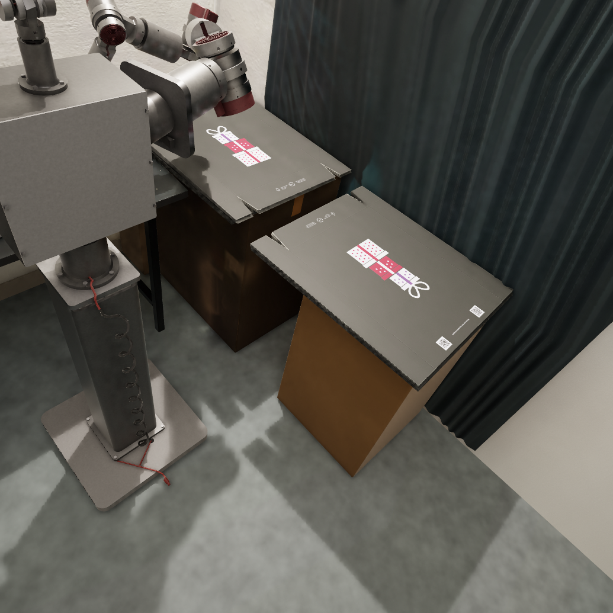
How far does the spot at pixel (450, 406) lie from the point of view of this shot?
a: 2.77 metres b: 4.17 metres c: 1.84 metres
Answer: c
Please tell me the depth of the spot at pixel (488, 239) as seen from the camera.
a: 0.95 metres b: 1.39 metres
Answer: b
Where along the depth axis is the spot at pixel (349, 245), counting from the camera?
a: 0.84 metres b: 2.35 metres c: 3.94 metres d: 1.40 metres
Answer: d
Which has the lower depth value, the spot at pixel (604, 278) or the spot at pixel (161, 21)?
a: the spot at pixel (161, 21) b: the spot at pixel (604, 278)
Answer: b
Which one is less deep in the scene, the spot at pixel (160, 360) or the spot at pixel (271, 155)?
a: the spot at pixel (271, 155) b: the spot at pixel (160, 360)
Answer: a
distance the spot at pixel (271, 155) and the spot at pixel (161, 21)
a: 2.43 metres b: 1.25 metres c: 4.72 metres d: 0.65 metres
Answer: d
